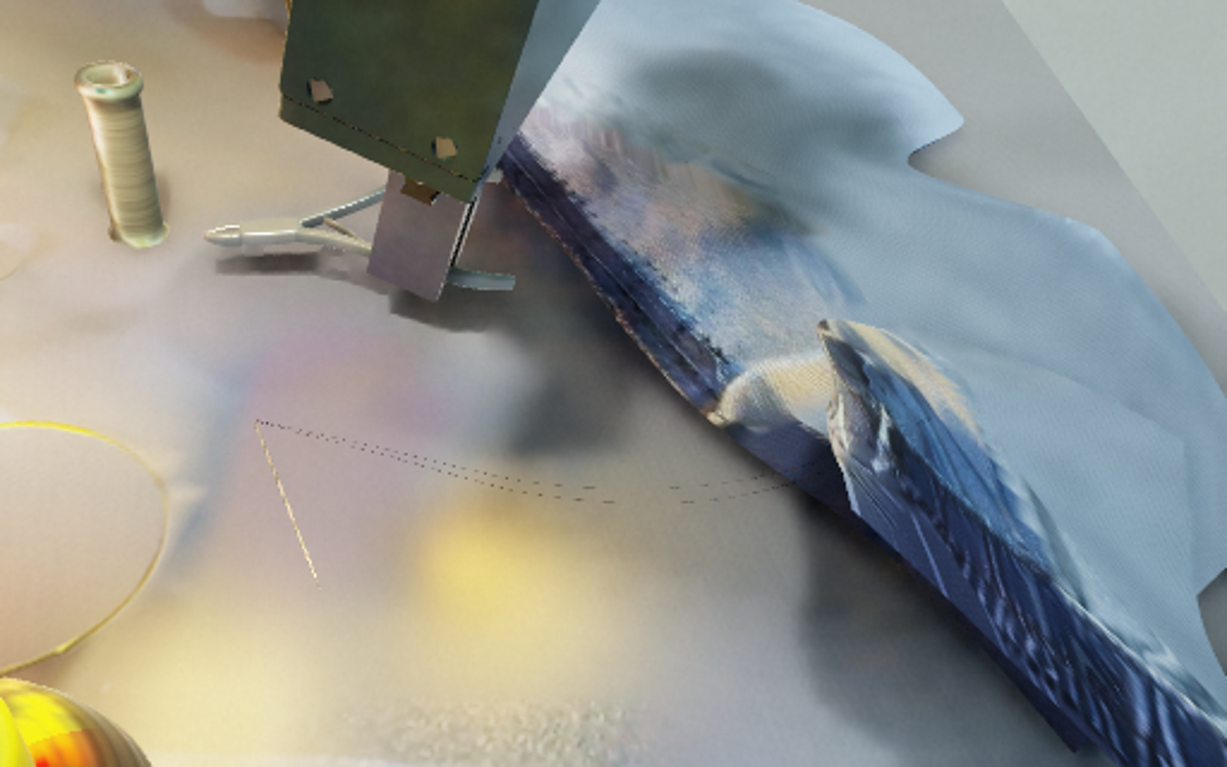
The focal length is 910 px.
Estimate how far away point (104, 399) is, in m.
0.256
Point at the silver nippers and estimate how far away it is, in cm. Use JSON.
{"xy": [283, 228], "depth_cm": 30.0}
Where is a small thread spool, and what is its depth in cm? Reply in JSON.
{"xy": [128, 140], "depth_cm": 28.6}
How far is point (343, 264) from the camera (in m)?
0.323
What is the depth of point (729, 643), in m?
0.236
